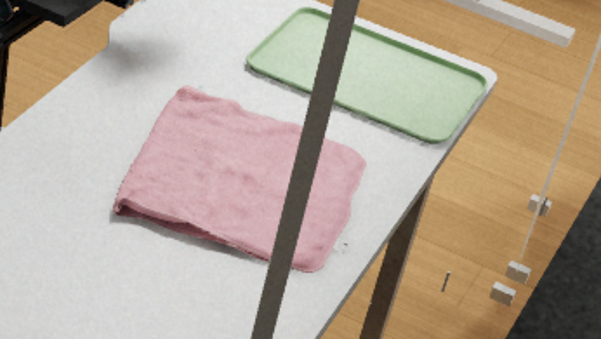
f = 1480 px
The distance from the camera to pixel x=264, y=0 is 9 feet.
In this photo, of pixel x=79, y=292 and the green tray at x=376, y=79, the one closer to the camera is pixel x=79, y=292.
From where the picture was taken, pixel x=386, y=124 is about 8 feet away.
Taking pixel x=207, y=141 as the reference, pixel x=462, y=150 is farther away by 5 feet.
